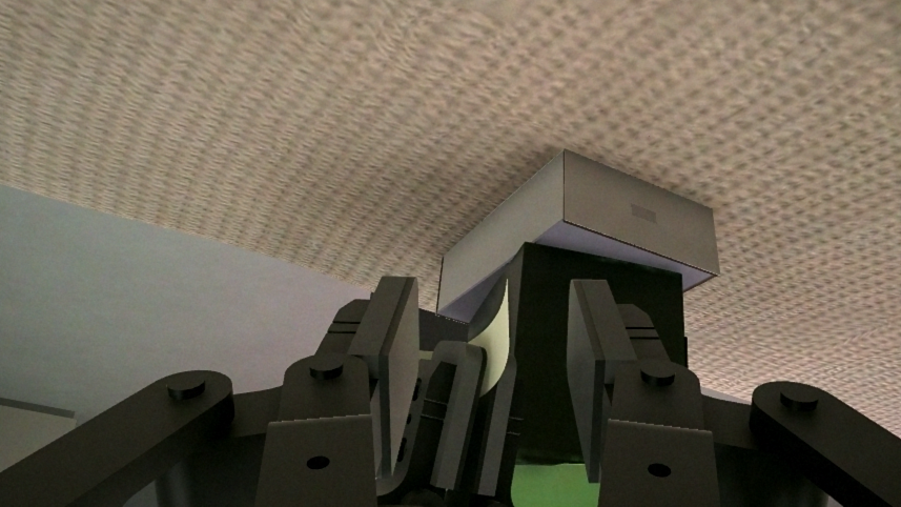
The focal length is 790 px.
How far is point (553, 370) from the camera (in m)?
0.346
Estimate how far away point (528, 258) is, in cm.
36.8
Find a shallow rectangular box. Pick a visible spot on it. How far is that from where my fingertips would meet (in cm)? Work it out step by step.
Where the fingertips would meet: pixel (493, 335), depth ≈ 15.4 cm
Shallow rectangular box: pixel (658, 234), depth ≈ 38.2 cm
Ahead = object depth − fingertip depth = 38.2 − 15.4 = 22.8 cm
Right of the fingertips ≈ 8.2 cm
Down from the fingertips ≈ -1.1 cm
Total distance = √(ahead² + right² + down²) = √(22.8² + 8.2² + (-1.1)²) = 24.3 cm
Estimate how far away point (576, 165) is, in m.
0.375
